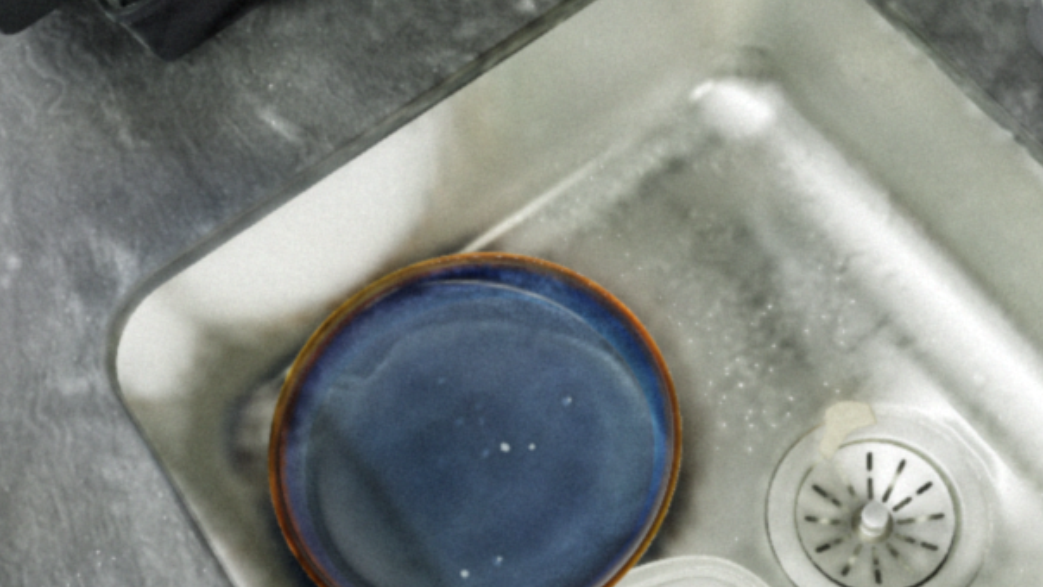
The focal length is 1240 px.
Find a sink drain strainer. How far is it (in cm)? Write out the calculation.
Pixel: (850, 518)
Endpoints: (796, 517), (954, 517)
Apparent size = 954 − 796 = 158 px
Actual size ≈ 8.2 cm
Depth = focal length × actual size ÷ apparent size = 1240 × 8.2 ÷ 158 = 64.4 cm
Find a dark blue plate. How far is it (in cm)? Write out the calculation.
Pixel: (522, 411)
Endpoints: (268, 448), (682, 448)
Apparent size = 682 − 268 = 414 px
Actual size ≈ 22.0 cm
Depth = focal length × actual size ÷ apparent size = 1240 × 22.0 ÷ 414 = 65.9 cm
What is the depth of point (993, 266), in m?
0.644
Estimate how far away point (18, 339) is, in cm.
56.7
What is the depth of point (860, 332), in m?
0.683
